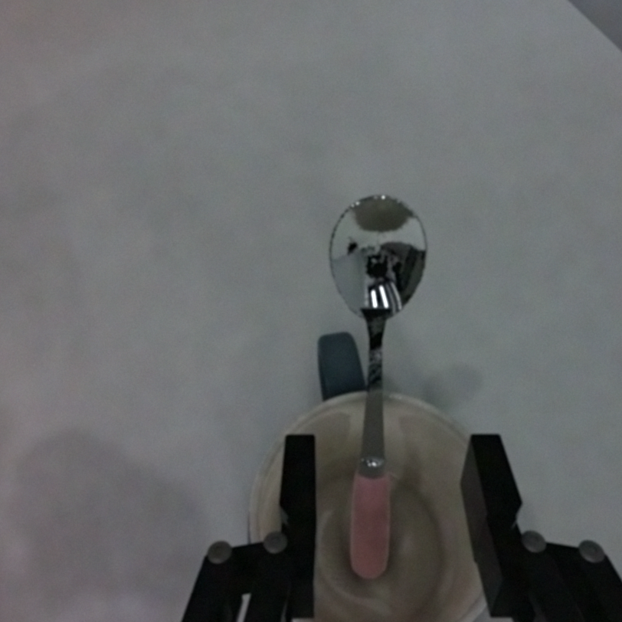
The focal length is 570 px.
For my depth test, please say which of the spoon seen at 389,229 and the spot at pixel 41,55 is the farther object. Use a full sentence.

Of the spoon seen at 389,229 and the spot at pixel 41,55, the more distant from the viewpoint is the spot at pixel 41,55.

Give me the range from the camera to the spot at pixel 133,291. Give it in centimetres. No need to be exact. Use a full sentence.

From the lens, the spot at pixel 133,291 is about 32 cm away.

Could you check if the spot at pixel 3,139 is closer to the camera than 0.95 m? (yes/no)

Yes.

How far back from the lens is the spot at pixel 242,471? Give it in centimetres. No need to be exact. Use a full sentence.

The range from the camera to the spot at pixel 242,471 is 26 cm.

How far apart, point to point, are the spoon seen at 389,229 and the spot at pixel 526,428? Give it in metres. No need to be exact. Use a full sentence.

The actual distance between the spoon seen at 389,229 and the spot at pixel 526,428 is close to 0.16 m.

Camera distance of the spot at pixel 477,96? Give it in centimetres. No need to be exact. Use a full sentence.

The spot at pixel 477,96 appears at a camera distance of 39 cm.

